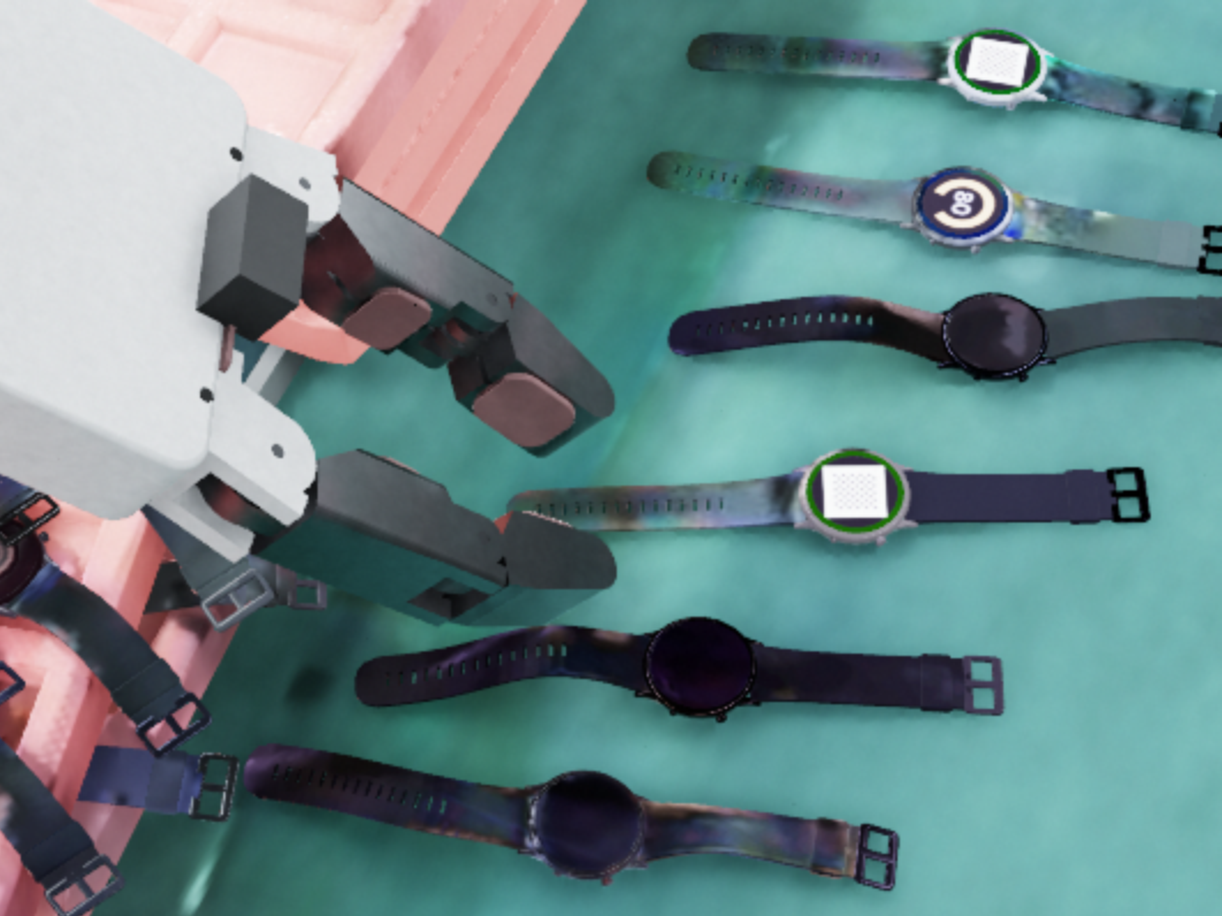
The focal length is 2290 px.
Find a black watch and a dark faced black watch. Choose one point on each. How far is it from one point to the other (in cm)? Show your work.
Black watch: at (668, 659), depth ~ 88.1 cm
Dark faced black watch: at (594, 820), depth ~ 84.8 cm
Gap across the image ~ 6.5 cm
Depth gap = 88.1 - 84.8 = 3.3 cm
Distance = sqrt(gap across the image**2 + depth gap**2) = sqrt(6.5**2 + 3.3**2) = 7.3 cm
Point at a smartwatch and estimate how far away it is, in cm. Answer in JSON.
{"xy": [132, 673], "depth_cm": 83.2}
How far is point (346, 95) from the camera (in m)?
0.896
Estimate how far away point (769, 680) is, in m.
0.878
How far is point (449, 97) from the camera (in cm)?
97.3
